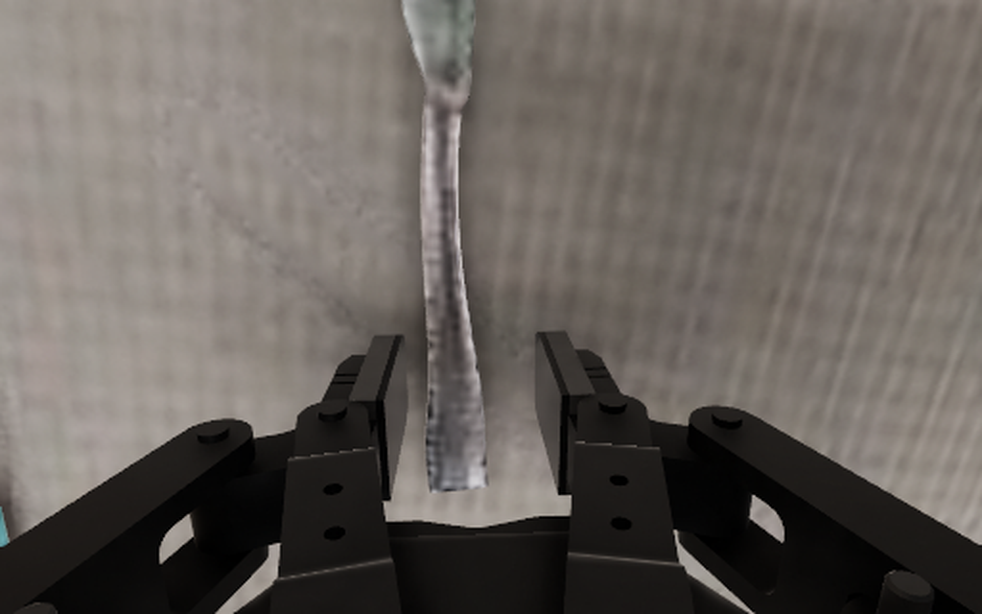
> how far forward must the claw go to be level with the silver knife @ (451, 62)
[m] Round it.
0.03 m
> wrist cam: the silver knife @ (451, 62) above or below the jaws' center line, how far
1: down 0.07 m
2: up 0.07 m
2
> Which is closest to the gripper fingers — the spot at (432, 91) or the spot at (442, 405)?
1: the spot at (442, 405)
2: the spot at (432, 91)
1
> camera view, up or down, to get the fingers pointed at the spot at (442, 196)
1: down
2: up
2
